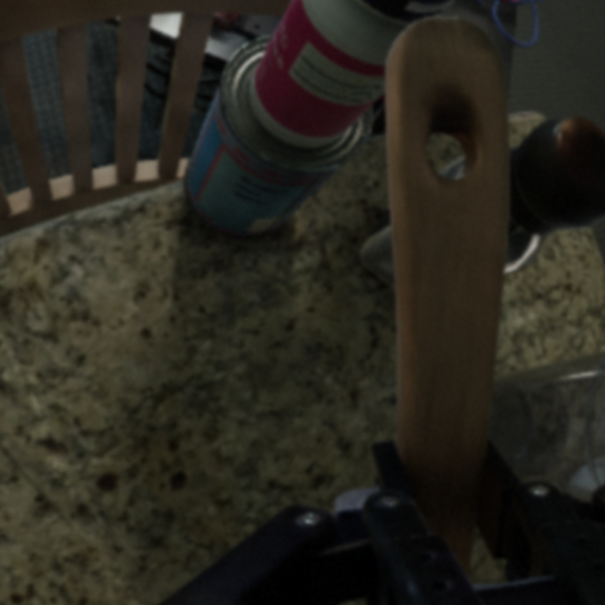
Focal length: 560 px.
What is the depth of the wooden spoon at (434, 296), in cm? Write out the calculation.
Physical span ≈ 2.7 cm
Endpoints: (396, 296), (501, 296)
Apparent span = 501 - 396 = 105 px
Depth = focal length × physical span / apparent span = 560 × 2.7 / 105 = 14.4 cm
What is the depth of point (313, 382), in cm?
34.9
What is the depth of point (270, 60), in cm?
20.0
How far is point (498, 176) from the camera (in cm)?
12.8
